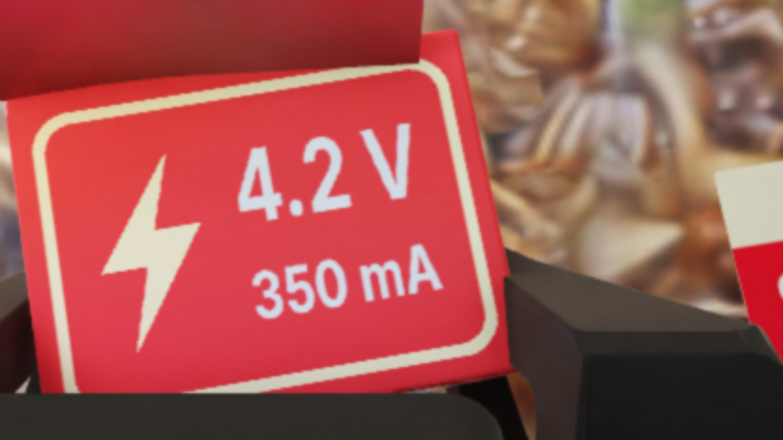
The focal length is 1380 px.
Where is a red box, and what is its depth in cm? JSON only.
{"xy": [154, 240], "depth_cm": 15.9}
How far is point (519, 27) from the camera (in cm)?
27.5
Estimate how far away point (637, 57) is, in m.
0.273
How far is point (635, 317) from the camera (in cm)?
13.6
